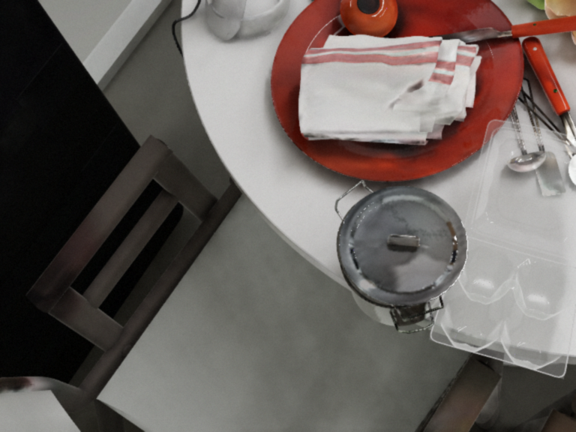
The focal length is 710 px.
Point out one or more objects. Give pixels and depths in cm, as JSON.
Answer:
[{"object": "white vr controller", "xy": [232, 13], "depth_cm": 78.8}, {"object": "white striped towel", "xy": [397, 105], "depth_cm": 66.2}, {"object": "red-handled spoon", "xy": [555, 97], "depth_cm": 69.4}, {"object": "red-handled knife", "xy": [470, 34], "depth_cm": 73.7}, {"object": "round metal container", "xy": [339, 258], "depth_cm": 58.0}]

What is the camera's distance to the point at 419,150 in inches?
27.71

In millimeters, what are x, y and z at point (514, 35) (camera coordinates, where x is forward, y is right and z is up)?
(714, 227, 181)

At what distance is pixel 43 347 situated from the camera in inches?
51.88

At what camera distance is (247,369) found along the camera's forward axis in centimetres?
103.1

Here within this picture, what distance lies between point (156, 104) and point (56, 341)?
0.64 m

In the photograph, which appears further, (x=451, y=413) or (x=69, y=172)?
(x=69, y=172)

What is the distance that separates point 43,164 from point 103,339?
0.29 meters

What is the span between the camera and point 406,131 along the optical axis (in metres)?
0.67

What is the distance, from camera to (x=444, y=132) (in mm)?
711

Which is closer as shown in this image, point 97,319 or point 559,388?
point 97,319

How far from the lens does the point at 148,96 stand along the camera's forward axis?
5.684 ft

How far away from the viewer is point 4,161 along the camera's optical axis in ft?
3.40

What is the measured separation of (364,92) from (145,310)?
550mm

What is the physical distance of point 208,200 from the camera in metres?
1.08

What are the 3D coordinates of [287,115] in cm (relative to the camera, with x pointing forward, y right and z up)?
(73.7, 0.0, 10.5)

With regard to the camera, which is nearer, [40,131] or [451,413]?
[451,413]

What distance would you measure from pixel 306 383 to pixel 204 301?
197 mm
